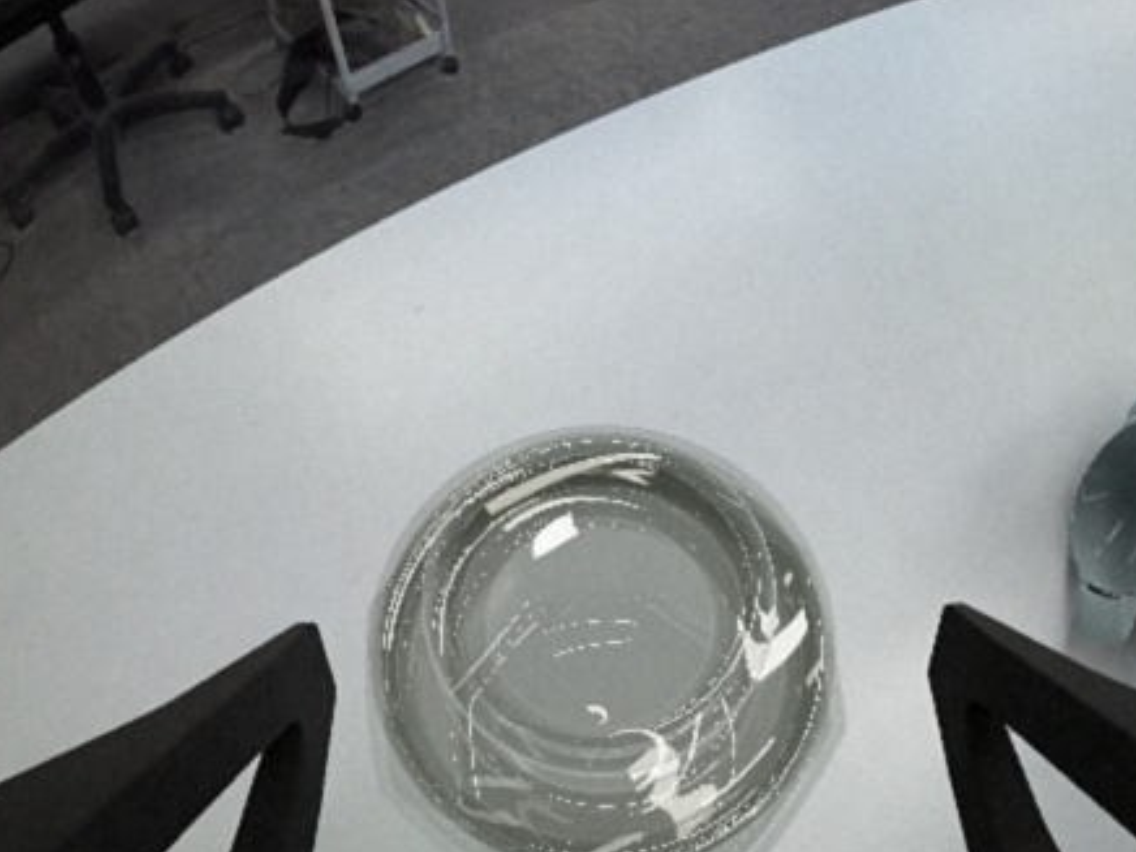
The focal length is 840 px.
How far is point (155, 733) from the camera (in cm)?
7.3
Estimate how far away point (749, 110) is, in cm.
45.0
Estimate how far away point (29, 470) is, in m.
0.337
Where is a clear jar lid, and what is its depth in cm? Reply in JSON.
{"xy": [676, 587], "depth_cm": 13.9}
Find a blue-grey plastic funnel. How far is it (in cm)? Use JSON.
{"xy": [1129, 504], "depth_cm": 33.3}
